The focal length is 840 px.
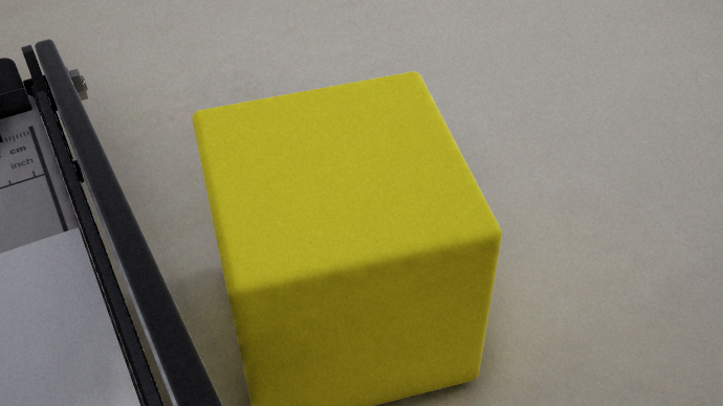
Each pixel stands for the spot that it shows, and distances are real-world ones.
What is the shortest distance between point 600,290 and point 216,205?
4.79 inches

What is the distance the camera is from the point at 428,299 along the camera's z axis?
19.1 centimetres

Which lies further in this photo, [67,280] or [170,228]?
[170,228]

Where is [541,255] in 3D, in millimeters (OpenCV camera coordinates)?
(55, 16, 256)

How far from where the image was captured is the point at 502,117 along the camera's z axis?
0.300 m

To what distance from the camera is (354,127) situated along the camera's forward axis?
20.5 centimetres

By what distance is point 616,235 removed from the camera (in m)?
0.261

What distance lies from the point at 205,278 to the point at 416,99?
0.088 m

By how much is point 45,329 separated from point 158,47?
16.9 centimetres

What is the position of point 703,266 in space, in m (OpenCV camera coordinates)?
(0.103, 0.019, 0.252)

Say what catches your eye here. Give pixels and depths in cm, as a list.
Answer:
- yellow cube [403,278]: 18.3 cm
- grey paper cutter [35,200]: 21.8 cm

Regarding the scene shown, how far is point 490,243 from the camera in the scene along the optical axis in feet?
0.598

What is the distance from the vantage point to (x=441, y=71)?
31.9 cm

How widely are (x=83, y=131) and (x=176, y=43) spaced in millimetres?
134

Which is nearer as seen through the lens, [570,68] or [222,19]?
[570,68]

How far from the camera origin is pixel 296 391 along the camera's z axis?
204 mm

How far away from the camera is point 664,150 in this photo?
0.288 metres

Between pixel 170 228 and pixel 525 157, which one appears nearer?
pixel 170 228
